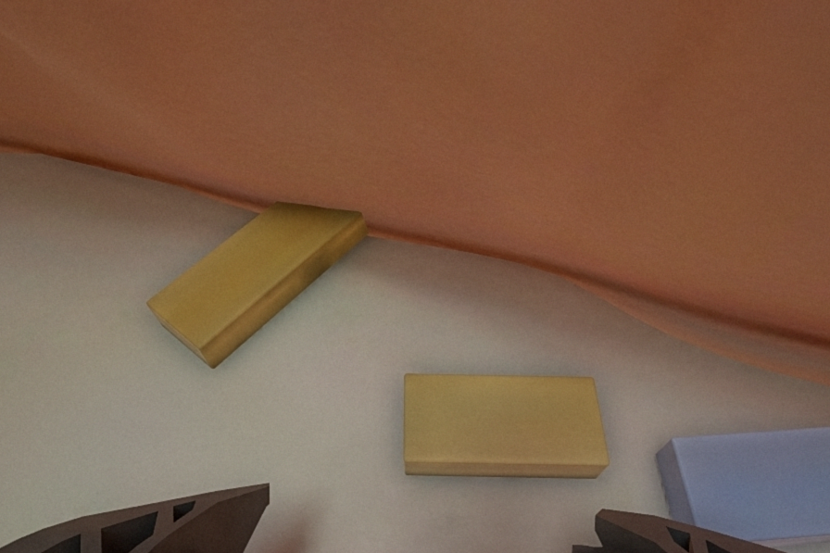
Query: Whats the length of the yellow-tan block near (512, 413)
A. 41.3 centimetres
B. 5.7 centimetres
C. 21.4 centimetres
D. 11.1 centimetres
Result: B.
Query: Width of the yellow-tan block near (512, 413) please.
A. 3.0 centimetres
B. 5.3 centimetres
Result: A.
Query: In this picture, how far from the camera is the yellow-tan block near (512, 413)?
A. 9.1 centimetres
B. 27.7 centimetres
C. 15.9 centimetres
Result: C.
